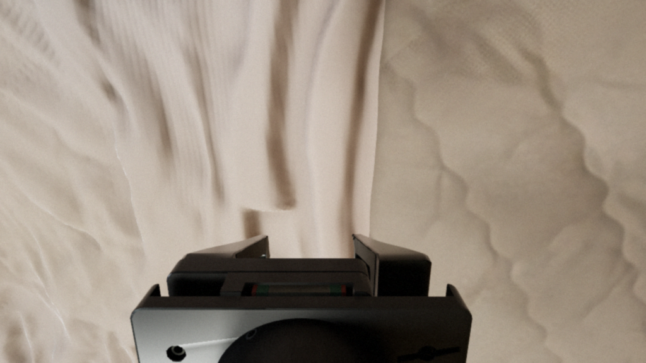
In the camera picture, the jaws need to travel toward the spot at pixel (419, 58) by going up.
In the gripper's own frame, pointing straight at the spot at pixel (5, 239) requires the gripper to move down.
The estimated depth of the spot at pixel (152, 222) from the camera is 33 centimetres.
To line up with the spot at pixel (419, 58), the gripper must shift right.
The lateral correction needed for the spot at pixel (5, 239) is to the left.
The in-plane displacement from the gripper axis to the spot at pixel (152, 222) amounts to 14 centimetres to the left and 4 centimetres down.
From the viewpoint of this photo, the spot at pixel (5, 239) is 37 centimetres away.
